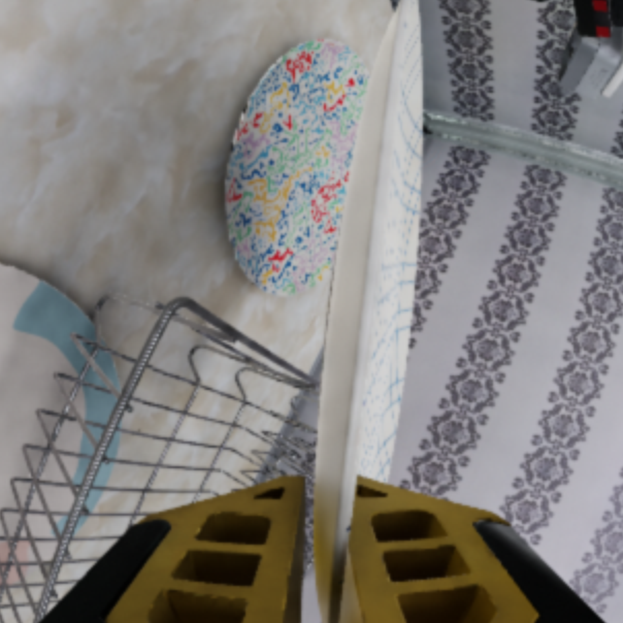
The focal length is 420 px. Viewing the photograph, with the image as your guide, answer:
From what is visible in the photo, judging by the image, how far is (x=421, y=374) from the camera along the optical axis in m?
0.555

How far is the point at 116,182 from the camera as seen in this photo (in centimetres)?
23.1

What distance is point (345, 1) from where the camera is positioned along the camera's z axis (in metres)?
0.334

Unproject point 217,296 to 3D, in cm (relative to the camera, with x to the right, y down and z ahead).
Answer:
(-7.9, -1.3, 35.3)

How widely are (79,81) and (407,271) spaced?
0.770 ft

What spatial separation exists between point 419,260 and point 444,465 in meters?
0.293

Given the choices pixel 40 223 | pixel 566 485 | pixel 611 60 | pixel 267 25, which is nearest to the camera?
pixel 611 60

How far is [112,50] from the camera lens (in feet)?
0.620

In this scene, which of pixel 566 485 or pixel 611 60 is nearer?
pixel 611 60

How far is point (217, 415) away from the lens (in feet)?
1.361

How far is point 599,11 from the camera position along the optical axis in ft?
0.347

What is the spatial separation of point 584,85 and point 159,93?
247mm

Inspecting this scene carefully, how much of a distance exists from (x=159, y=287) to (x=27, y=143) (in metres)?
0.144

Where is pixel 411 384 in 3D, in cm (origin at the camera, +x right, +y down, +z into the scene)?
(13.4, 10.0, 55.6)

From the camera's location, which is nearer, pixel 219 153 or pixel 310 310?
pixel 219 153

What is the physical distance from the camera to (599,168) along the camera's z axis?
510 millimetres

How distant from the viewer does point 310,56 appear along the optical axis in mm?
318
